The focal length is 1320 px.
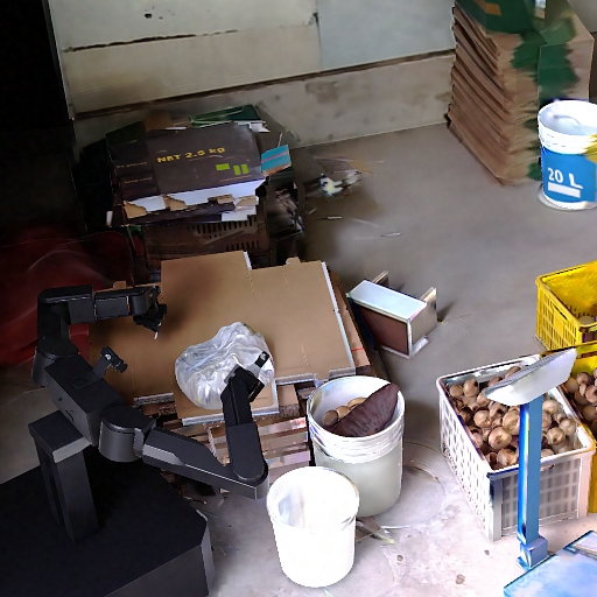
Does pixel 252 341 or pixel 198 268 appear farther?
pixel 198 268

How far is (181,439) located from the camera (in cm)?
347.9

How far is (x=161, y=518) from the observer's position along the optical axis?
385.8cm

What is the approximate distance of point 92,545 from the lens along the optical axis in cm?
378.8

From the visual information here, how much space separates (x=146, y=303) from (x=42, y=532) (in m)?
0.78

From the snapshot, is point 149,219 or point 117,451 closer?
point 117,451

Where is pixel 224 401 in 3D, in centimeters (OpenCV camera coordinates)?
(-20.2, 28.1, 360.1)

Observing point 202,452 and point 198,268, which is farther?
point 198,268

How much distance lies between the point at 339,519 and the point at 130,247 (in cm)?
180.6

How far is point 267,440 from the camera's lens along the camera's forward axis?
13.763ft

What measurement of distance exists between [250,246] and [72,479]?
1.51 metres

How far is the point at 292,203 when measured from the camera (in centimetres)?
543.1

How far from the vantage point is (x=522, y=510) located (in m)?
3.78

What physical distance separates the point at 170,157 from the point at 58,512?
1.55m

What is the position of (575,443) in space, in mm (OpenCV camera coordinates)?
(845, 443, 4036)

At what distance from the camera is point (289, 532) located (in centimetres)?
380.0

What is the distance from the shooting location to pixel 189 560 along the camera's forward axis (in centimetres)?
376.3
